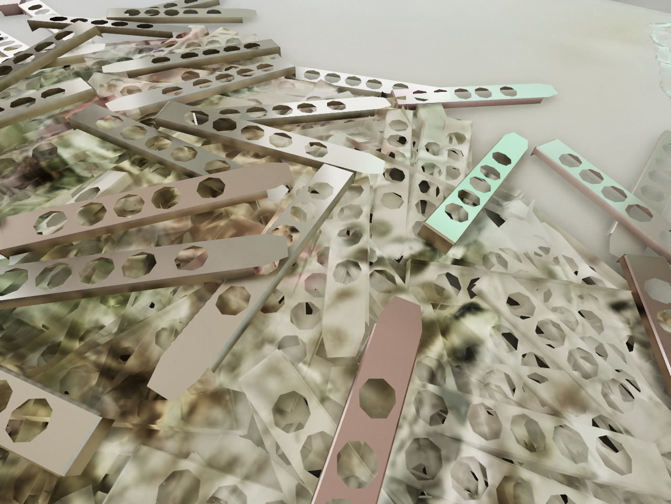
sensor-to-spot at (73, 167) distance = 18.5 centimeters
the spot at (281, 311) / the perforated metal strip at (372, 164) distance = 9.0 centimeters
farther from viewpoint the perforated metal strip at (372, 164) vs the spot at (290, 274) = the perforated metal strip at (372, 164)
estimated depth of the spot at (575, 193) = 19.9 centimeters
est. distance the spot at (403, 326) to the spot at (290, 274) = 5.3 centimeters
